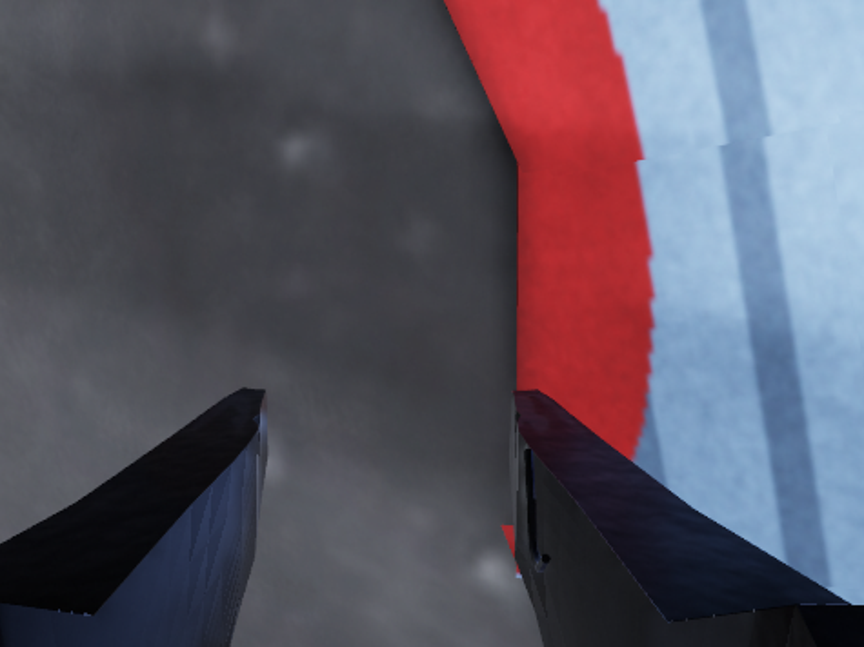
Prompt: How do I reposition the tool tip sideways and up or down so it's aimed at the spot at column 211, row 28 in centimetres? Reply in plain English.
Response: Needs 4.2cm left and 3.3cm up to point at the spot at column 211, row 28.

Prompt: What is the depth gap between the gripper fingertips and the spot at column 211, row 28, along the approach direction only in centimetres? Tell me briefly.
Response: 11.3cm along the approach axis.

